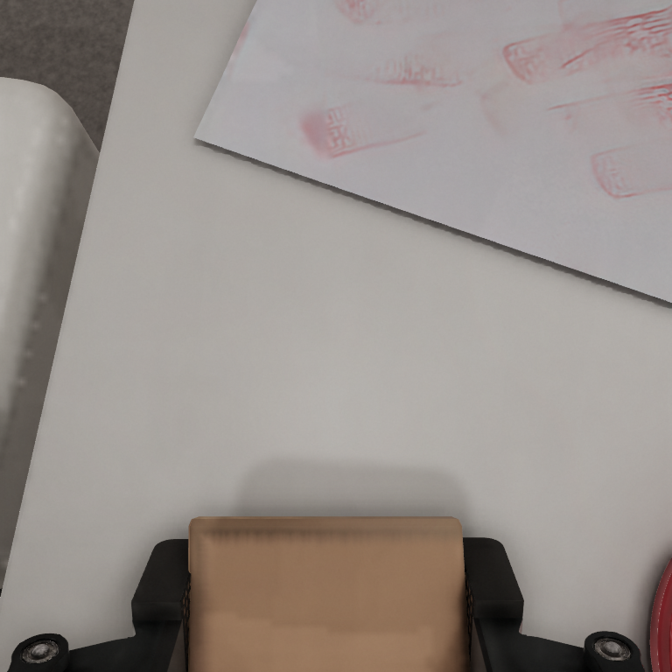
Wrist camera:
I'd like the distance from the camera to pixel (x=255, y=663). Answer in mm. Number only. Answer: 124
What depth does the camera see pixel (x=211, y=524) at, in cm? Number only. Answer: 12.9
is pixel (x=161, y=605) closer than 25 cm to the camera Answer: Yep.
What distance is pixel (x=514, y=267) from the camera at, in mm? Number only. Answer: 173
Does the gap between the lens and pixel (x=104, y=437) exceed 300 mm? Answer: Nope.
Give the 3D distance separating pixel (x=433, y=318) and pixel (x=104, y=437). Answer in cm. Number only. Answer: 7.4
